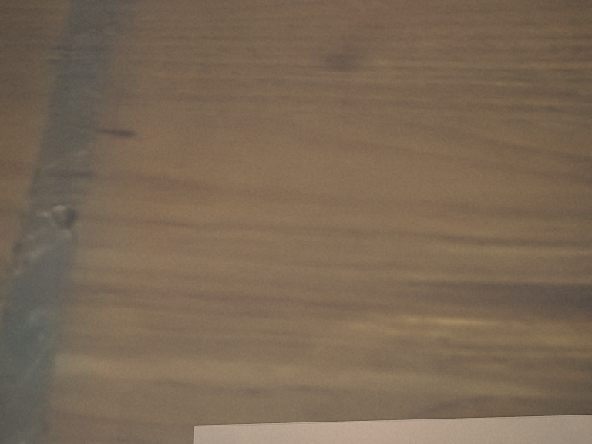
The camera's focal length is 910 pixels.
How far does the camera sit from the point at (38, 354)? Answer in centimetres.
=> About 27.5 centimetres from the camera.
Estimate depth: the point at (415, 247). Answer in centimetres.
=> Looks like 28.8 centimetres.
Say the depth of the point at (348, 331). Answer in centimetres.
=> Its depth is about 27.6 centimetres.
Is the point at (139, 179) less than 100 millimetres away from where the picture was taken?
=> No
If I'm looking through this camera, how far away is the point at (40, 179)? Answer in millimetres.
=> 302 millimetres.
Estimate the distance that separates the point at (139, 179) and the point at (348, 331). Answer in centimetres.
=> Straight line: 8.7 centimetres.
